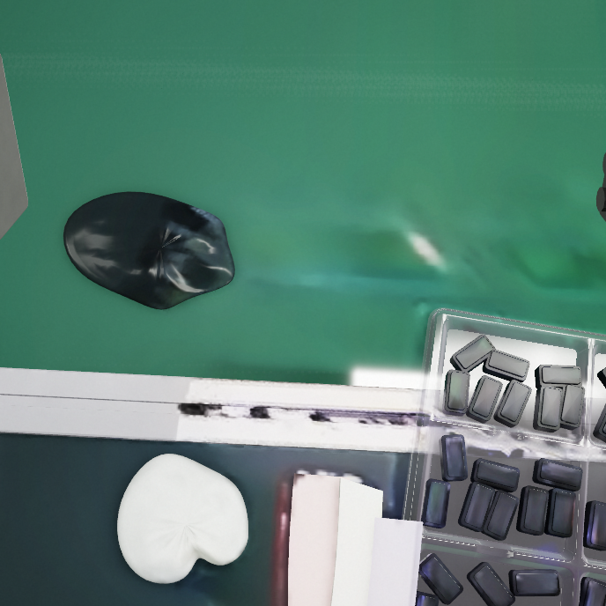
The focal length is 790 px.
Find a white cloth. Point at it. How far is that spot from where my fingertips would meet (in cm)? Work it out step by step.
Where the fingertips would meet: at (313, 105), depth ≈ 10.9 cm
White cloth: at (171, 490), depth ≈ 47.5 cm
Ahead = object depth - fingertip depth = 47.5 - 10.9 = 36.6 cm
Right of the fingertips ≈ -9.7 cm
Down from the fingertips ≈ 15.4 cm
Total distance = sqrt(ahead^2 + right^2 + down^2) = sqrt(36.6^2 + (-9.7)^2 + 15.4^2) = 40.9 cm
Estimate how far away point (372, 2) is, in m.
0.624
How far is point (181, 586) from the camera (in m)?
0.469
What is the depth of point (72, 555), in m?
0.474
